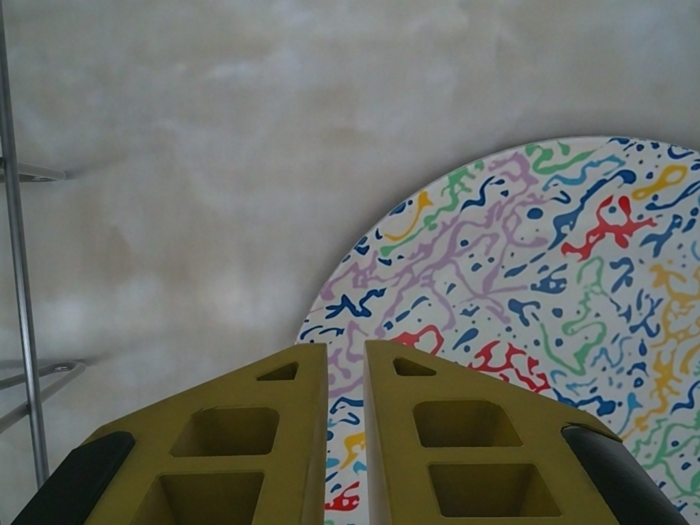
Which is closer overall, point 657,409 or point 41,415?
point 41,415

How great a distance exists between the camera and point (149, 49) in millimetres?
223

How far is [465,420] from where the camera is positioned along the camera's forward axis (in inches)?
2.86

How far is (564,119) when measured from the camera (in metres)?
0.230

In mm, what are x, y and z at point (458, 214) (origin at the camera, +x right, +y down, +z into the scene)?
(42, -19, 223)

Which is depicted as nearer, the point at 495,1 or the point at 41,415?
the point at 41,415

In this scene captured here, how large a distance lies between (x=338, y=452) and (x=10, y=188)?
15.2 cm

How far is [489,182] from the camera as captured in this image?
0.220 meters

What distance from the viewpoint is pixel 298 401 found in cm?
7.1

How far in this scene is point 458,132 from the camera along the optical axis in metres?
0.229

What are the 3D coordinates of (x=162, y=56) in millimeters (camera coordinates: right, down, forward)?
(-73, -80, 223)

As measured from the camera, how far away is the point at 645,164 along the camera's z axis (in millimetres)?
221

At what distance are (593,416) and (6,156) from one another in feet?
0.540

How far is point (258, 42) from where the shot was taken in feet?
0.734

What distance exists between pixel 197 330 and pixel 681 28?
22.9 centimetres

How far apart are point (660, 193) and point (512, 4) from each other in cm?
9.5
